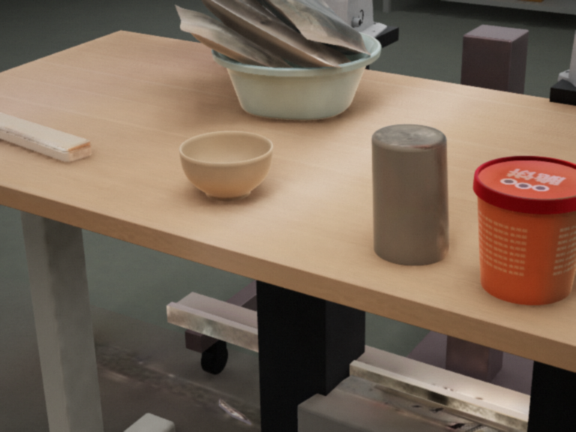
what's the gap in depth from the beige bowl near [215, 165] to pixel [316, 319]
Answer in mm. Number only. 689
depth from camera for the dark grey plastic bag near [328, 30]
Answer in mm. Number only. 1275
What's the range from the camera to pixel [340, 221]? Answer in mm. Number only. 1041
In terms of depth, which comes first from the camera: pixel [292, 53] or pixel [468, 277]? pixel [468, 277]
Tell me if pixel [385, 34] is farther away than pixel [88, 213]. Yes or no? yes
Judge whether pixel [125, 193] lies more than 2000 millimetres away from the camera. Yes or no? no
